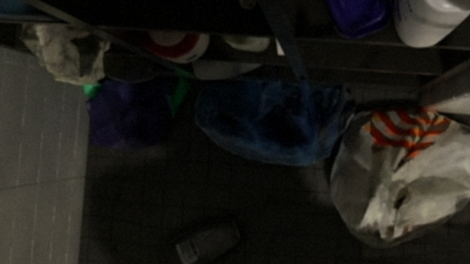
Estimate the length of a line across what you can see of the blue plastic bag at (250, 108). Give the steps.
Actual size ~ 31.7 cm
Endpoints: (198, 94), (341, 134)
Size in pixels = sqrt((341 - 198)**2 + (134 - 94)**2) = 148 px
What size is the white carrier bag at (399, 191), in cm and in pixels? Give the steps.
Actual size ~ 31.4 cm
Endpoints: (380, 248), (427, 109)
Size in pixels = sqrt((427 - 380)**2 + (248 - 109)**2) = 147 px
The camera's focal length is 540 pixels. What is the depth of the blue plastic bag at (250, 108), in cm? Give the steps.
Distance from the camera = focal length * actual size / size in pixels = 540 * 31.7 / 148 = 115.7 cm
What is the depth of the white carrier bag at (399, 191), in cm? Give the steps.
Distance from the camera = focal length * actual size / size in pixels = 540 * 31.4 / 147 = 115.3 cm
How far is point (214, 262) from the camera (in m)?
1.271
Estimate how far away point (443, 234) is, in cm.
124.3
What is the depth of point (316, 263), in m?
1.256
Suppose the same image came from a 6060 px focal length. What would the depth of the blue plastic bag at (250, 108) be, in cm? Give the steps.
Distance from the camera = focal length * actual size / size in pixels = 6060 * 31.7 / 148 = 1298.0 cm
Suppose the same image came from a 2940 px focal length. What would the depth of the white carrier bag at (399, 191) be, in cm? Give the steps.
Distance from the camera = focal length * actual size / size in pixels = 2940 * 31.4 / 147 = 628.0 cm
